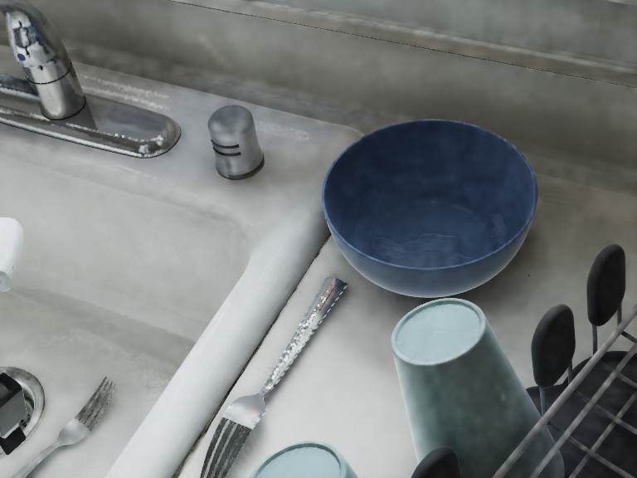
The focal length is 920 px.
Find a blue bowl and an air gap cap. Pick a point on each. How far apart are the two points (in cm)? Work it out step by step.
Blue bowl: at (406, 240), depth ≈ 77.3 cm
Air gap cap: at (246, 157), depth ≈ 83.1 cm
Offset across the image ≈ 15.8 cm
Depth offset = 83.1 - 77.3 = 5.8 cm
Distance = sqrt(offset across the image^2 + depth offset^2) = sqrt(15.8^2 + 5.8^2) = 16.8 cm
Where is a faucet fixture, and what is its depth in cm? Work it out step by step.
Position in the image: (26, 24)
Edges: (7, 36), (52, 23)
Size in the image = sqrt((52 - 7)^2 + (36 - 23)^2) = 47 px
Physical size ≈ 4.2 cm
Depth = focal length * physical size / size in the image = 920 * 4.2 / 47 = 82.2 cm
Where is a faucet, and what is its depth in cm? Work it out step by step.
Position in the image: (80, 113)
Edges: (28, 82), (177, 122)
Size in the image = sqrt((177 - 28)^2 + (122 - 82)^2) = 154 px
Physical size ≈ 14.6 cm
Depth = focal length * physical size / size in the image = 920 * 14.6 / 154 = 87.2 cm
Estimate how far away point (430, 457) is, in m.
0.487
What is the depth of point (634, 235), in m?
0.757
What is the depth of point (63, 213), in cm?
93.6
